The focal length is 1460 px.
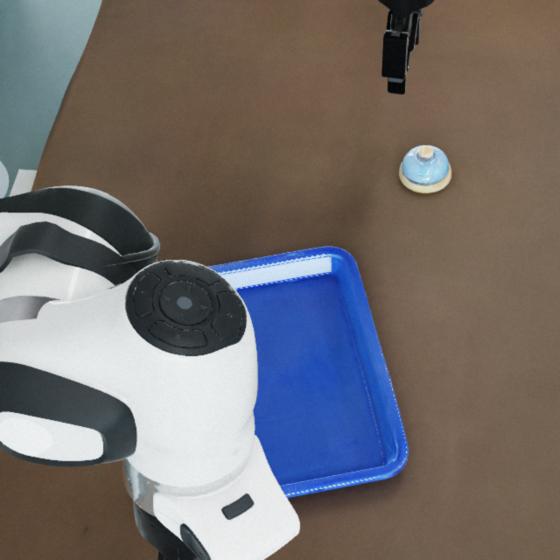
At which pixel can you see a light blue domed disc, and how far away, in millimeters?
(420,169), 1833 millimeters

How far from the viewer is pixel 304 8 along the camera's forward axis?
6.869 feet

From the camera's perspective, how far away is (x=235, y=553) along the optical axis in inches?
35.98

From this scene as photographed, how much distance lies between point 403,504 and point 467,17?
31.52 inches

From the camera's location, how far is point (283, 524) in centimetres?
92.9

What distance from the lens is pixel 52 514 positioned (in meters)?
1.577

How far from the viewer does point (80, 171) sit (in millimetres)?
1909

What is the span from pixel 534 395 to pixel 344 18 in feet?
2.264

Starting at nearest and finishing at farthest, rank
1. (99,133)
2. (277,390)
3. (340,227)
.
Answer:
(277,390) → (340,227) → (99,133)

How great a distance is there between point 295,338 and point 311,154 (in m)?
0.304

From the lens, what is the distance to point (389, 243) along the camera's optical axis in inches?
70.75

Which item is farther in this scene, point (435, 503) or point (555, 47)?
point (555, 47)

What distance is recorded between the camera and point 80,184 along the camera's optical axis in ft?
6.216

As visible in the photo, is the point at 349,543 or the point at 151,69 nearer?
the point at 349,543

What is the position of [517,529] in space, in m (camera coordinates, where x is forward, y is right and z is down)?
(1.531, 0.249, 0.262)

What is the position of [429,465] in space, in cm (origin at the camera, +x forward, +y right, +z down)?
(158.8, 16.2, 20.2)

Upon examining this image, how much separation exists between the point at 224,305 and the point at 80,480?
31.61 inches

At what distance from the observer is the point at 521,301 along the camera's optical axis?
1.727 meters
